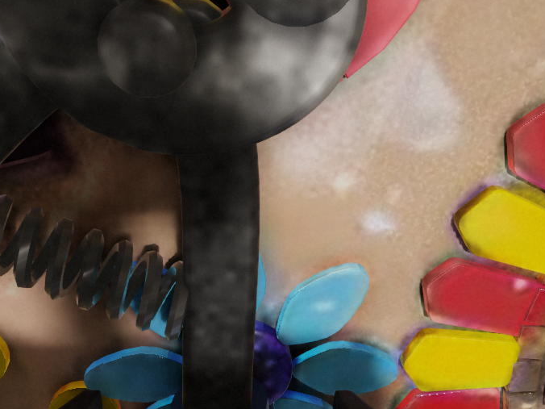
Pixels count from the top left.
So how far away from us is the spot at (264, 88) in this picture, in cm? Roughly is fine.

9 cm

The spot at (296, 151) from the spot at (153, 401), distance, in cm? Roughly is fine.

6 cm

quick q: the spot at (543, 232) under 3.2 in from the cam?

nope

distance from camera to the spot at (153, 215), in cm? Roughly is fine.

11 cm

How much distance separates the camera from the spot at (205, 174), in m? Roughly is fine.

0.10 m

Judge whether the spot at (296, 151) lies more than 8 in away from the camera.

nope

